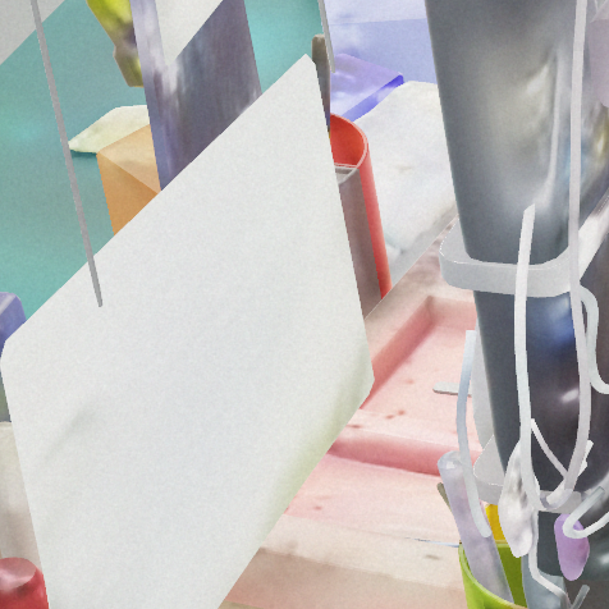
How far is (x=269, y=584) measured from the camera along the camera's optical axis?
1.650 m

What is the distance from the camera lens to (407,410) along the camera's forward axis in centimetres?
174.6

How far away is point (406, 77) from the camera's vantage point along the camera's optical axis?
7.005 feet

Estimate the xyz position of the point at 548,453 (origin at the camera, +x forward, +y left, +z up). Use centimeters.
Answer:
(122.0, -8.2, -5.0)

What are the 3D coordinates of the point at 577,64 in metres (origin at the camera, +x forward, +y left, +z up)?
(1.188, -0.090, 0.079)

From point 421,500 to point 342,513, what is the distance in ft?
0.122

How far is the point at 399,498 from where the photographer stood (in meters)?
1.686

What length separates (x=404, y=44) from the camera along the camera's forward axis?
2123 millimetres

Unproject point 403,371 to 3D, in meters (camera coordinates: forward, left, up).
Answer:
(1.774, -0.048, -0.033)

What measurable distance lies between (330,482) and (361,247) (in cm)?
13.8

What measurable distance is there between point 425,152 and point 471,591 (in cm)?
48.1

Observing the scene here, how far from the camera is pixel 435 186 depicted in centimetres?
188.8

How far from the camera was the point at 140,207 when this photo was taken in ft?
6.481

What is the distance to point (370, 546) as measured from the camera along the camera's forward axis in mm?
1629

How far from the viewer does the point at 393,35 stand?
2.120 m

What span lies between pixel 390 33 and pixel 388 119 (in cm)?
18.7
